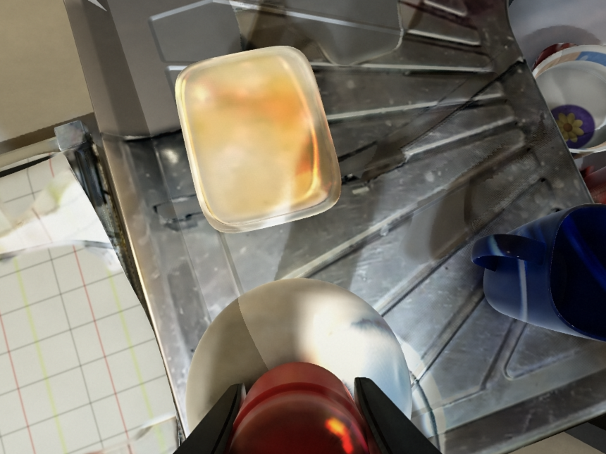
Measure point (297,326) to point (499,158), straight line.
(A) 8.5 inches
(B) 12.3 inches
(C) 17.9 inches
B
Estimate the true distance between point (275,400) and point (406,396).
(A) 1.3 inches
(B) 0.8 inches
(C) 2.1 inches
(D) 0.5 inches
C
How far away does point (499,158) sit from the point where this was shot?
(A) 13.4 inches
(B) 2.9 inches
(C) 4.9 inches
(D) 8.1 inches
A
So how far away from us is point (570,421) in this picture?
(A) 11.7 inches
(B) 5.8 inches
A
How far off is point (275,400) from whoever took this picture?
(A) 4.8 inches
(B) 2.6 inches
(C) 1.4 inches
B
